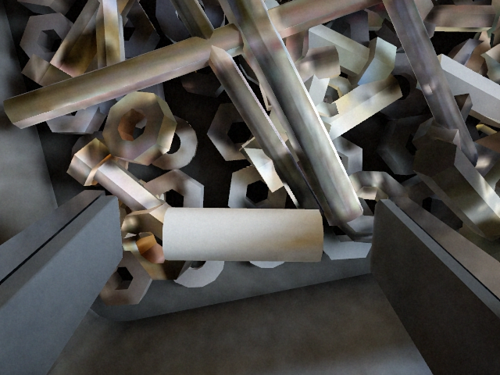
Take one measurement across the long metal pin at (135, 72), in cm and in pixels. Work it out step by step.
Physical span ≈ 5.9 cm
Edge pixels: (7, 116), (242, 37)
Span in the image = √((242 − 7)² + (116 − 37)²) = 248 px
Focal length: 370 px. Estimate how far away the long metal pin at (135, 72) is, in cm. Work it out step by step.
Distance from the camera = focal length × physical span ÷ span in the image = 370 × 5.9 ÷ 248 = 8.8 cm
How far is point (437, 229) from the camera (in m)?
0.062
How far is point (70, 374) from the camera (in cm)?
9.3
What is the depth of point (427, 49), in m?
0.089
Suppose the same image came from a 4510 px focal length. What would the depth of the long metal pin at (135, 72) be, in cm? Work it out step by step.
Distance from the camera = focal length × physical span ÷ span in the image = 4510 × 5.9 ÷ 248 = 107.3 cm
